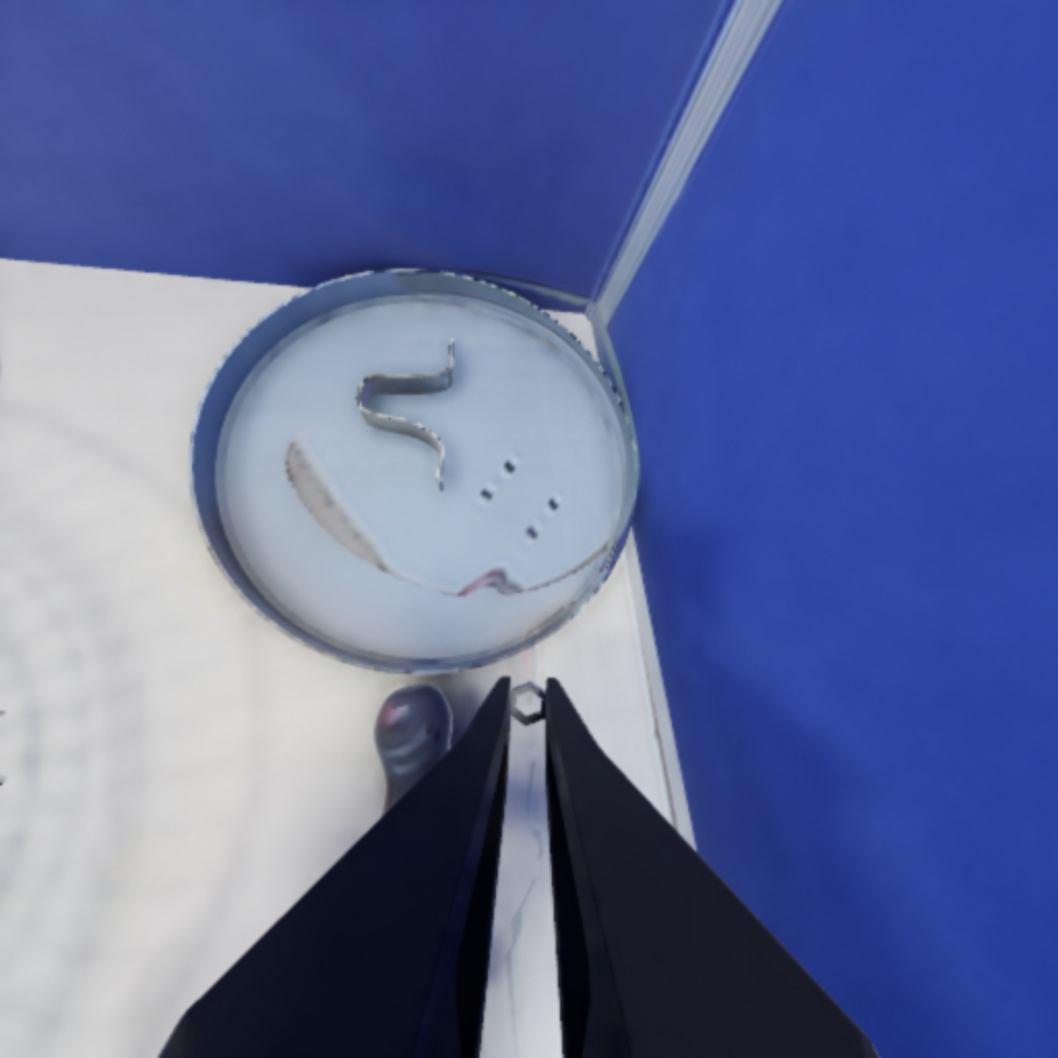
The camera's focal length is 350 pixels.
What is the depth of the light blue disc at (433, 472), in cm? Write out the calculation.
Actual size ≈ 20.5 cm
Opposite edges: (188, 472), (638, 472)
Size in the image = 638 - 188 = 450 px
Depth = focal length × actual size / size in the image = 350 × 20.5 / 450 = 15.9 cm
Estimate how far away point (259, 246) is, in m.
0.16
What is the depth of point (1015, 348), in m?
0.06
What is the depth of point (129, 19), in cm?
10.0
